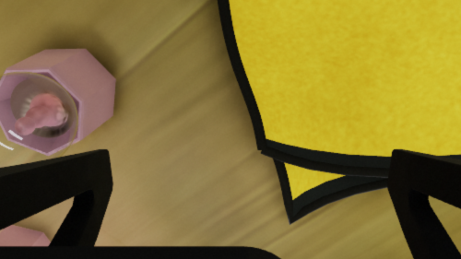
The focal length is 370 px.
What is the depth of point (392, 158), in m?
0.117
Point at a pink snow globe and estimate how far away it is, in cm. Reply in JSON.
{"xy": [29, 102], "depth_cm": 14.6}
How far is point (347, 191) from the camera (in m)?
0.206
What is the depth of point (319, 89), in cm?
18.1
